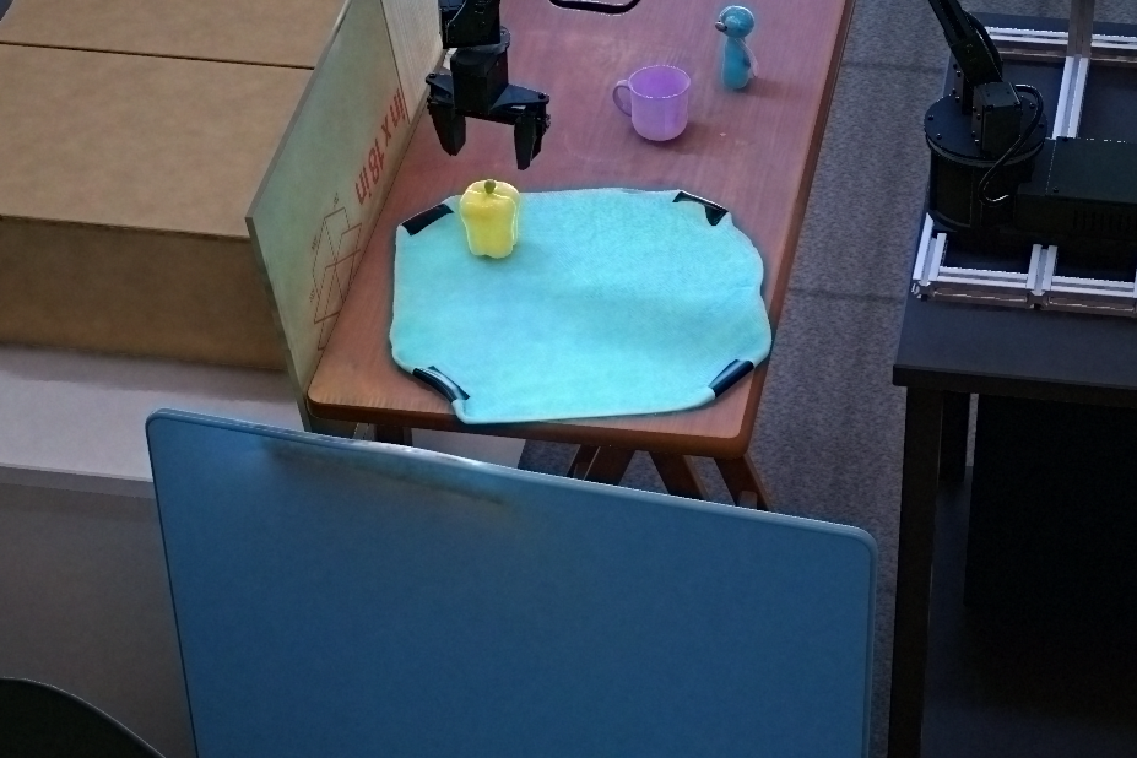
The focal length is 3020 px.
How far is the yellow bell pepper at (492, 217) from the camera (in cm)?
253.5
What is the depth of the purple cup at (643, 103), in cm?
265.3
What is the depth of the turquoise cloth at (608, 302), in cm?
237.2
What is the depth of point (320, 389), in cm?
230.8
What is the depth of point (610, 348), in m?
2.337
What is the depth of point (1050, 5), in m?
4.027
